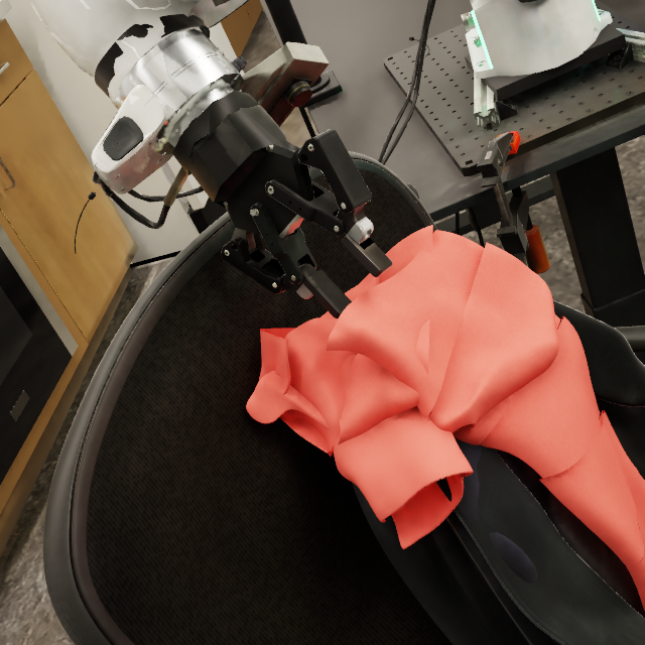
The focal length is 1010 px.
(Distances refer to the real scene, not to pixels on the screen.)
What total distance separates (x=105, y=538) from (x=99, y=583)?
0.094 ft

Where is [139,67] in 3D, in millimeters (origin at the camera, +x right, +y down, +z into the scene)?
(-131, -183, 722)

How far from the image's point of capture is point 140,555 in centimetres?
65.1

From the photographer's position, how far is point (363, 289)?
32.15 inches

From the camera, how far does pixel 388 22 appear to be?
5.744 ft

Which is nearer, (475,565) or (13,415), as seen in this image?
(475,565)

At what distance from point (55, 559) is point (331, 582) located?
0.242 m

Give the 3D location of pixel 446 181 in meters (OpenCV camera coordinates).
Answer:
(0.149, -0.168, 1.203)

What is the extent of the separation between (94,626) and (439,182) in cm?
74.6

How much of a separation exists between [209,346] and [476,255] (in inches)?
8.97

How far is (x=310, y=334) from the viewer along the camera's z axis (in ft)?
2.536

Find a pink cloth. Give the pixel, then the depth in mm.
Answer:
[358,407], 732 mm

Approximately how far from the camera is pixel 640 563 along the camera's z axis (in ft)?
2.433

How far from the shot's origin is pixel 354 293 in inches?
32.21

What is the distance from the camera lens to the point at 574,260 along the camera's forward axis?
136.0 centimetres

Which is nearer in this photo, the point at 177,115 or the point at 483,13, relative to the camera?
the point at 177,115

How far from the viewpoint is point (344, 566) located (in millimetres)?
796
